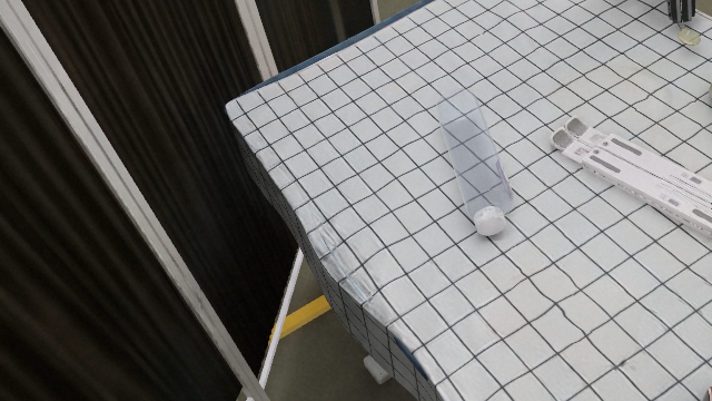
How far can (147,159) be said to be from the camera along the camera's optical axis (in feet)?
3.334

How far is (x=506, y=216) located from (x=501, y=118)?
7.38 inches

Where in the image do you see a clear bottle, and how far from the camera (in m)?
(484, 164), 0.858 m

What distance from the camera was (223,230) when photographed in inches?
50.14

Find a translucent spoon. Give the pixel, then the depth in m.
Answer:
(690, 39), 1.012 m

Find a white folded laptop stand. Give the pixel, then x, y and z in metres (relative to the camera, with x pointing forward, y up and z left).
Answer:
(681, 188), at (0.834, 0.015, -0.405)

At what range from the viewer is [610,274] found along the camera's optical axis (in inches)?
31.21

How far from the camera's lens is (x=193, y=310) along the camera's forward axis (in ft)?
3.784

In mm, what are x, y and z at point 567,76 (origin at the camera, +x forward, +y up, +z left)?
(1032, 191, -326)

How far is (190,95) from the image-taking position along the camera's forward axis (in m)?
1.137

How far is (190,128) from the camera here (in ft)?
3.746

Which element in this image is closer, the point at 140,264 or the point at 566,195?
the point at 566,195

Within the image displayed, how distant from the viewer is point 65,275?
2.876ft

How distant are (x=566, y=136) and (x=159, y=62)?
0.620 meters

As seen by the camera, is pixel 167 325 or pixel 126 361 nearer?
pixel 126 361

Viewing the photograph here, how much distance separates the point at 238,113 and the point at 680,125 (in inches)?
26.39

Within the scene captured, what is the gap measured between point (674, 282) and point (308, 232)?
0.461 metres

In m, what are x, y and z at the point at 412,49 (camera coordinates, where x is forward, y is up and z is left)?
(1.143, 0.257, -0.096)

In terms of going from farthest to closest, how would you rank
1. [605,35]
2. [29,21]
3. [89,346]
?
[605,35] > [89,346] > [29,21]

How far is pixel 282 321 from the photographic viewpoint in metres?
1.582
